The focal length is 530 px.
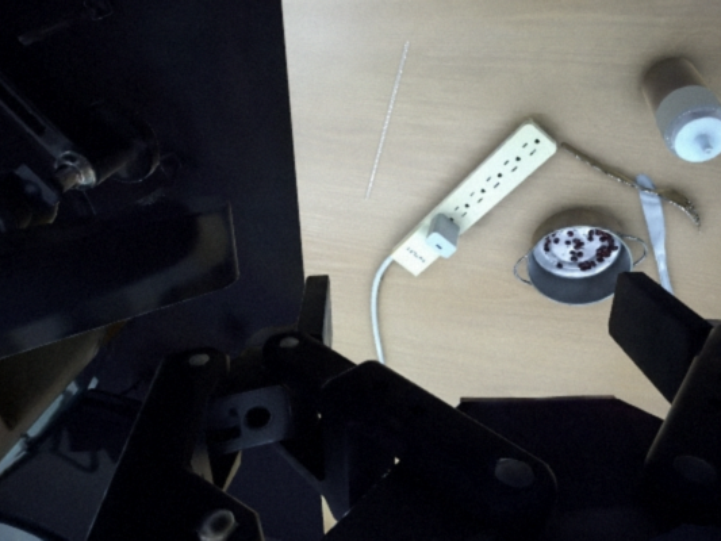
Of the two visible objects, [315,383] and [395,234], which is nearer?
[315,383]

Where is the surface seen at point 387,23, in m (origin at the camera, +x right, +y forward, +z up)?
(0.030, 0.588, 0.274)

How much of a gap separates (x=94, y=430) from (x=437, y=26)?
1709mm

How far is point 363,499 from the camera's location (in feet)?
0.263

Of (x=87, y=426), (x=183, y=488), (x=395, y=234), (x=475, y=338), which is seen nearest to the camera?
(x=183, y=488)

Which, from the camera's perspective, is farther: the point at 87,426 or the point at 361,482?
the point at 87,426

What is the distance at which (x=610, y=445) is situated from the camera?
88 mm

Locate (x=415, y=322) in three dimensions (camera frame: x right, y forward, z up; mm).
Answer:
(89, 845, -83)

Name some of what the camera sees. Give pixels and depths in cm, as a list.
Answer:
- clear straw [406,52]: 59.1 cm
- squeeze bottle [668,107]: 46.0 cm
- silver metal pot [567,288]: 70.1 cm
- thin metal utensil [668,194]: 60.7 cm
- white power strip [501,180]: 63.6 cm

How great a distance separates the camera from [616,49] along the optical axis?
54.5 centimetres

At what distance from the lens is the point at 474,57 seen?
1.921 feet

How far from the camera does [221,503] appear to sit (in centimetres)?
7.5

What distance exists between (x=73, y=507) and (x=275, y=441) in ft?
5.756

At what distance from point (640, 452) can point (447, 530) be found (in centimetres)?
3.7

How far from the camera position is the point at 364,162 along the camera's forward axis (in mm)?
699

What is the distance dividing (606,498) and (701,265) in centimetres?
70.6

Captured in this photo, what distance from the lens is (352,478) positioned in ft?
0.324

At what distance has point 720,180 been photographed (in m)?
0.595
